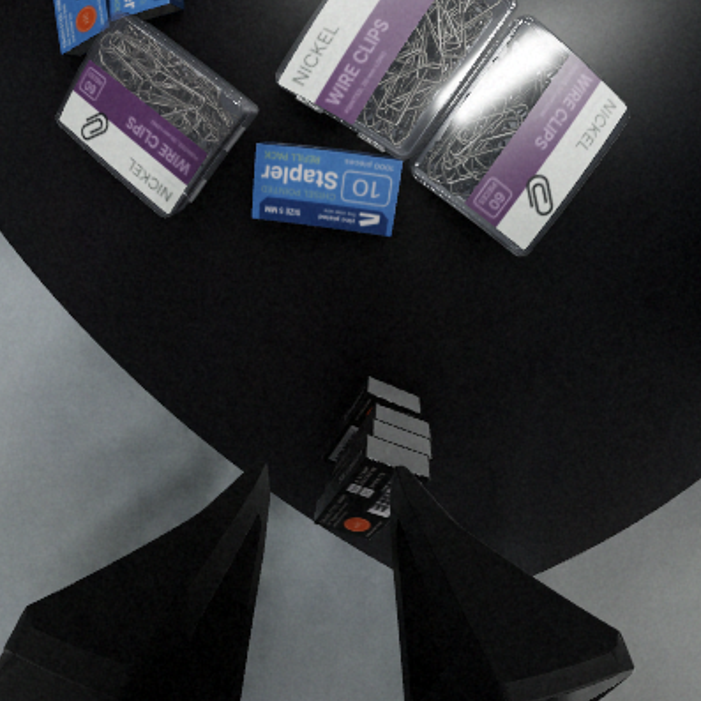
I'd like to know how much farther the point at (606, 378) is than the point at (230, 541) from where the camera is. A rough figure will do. 11 cm
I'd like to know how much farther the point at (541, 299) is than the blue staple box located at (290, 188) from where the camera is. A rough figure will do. 3 cm
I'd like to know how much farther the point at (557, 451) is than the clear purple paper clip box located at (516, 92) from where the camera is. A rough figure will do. 11 cm
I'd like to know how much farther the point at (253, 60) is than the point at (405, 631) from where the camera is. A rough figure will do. 4 cm
